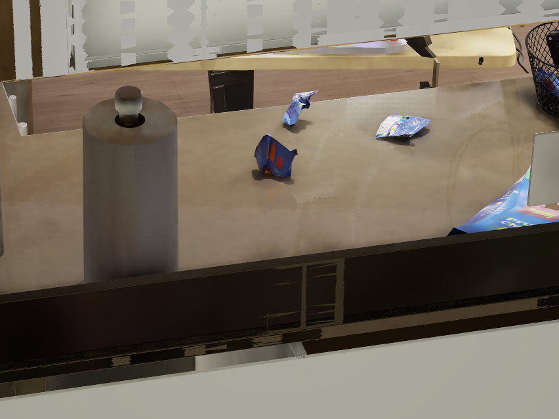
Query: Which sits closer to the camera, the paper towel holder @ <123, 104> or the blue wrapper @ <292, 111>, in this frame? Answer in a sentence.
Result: Of the paper towel holder @ <123, 104> and the blue wrapper @ <292, 111>, nearest the camera position is the paper towel holder.
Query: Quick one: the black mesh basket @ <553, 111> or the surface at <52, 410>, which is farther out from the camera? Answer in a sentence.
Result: Seen from the camera, of the surface at <52, 410> and the black mesh basket @ <553, 111> the further one is the black mesh basket @ <553, 111>.
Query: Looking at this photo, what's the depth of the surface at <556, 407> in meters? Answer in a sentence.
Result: From the viewpoint of this photo, the surface at <556, 407> is 3.49 m away.
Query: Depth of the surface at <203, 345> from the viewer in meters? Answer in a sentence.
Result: The surface at <203, 345> lies at roughly 3.28 m from the camera.
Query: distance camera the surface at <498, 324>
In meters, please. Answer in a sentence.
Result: Looking through the camera, the surface at <498, 324> is about 3.54 m away.
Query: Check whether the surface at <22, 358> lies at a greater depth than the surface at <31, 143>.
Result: No.
